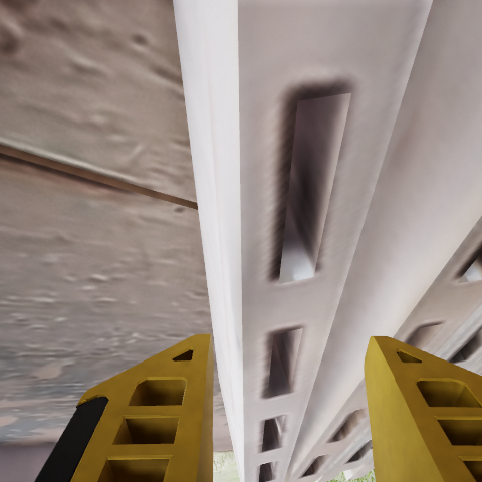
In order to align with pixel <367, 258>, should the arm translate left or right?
Right
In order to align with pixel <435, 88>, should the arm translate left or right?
Right
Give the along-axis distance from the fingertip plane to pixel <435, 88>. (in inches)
Approx. 0.7 inches
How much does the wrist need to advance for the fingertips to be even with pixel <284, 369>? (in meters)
Approx. 0.011 meters
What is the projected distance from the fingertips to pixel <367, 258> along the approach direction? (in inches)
Approx. 1.0 inches
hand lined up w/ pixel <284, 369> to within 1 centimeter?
No
